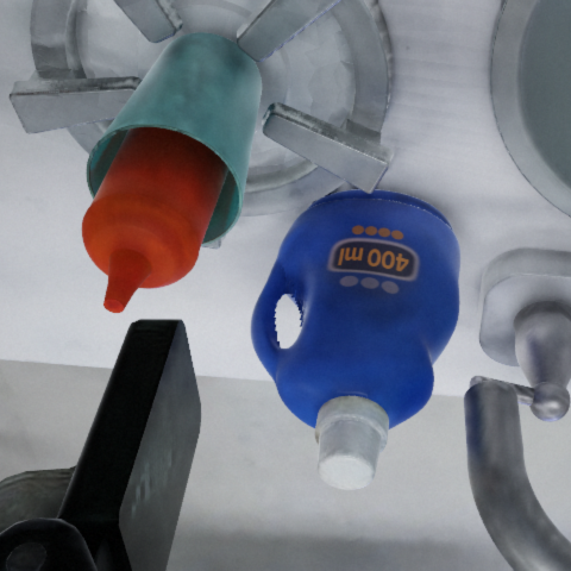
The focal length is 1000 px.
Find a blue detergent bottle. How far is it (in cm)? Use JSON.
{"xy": [357, 337], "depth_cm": 34.6}
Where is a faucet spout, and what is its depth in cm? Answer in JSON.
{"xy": [515, 528], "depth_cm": 31.3}
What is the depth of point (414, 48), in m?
0.365
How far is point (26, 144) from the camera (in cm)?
40.3
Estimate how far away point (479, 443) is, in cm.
33.3
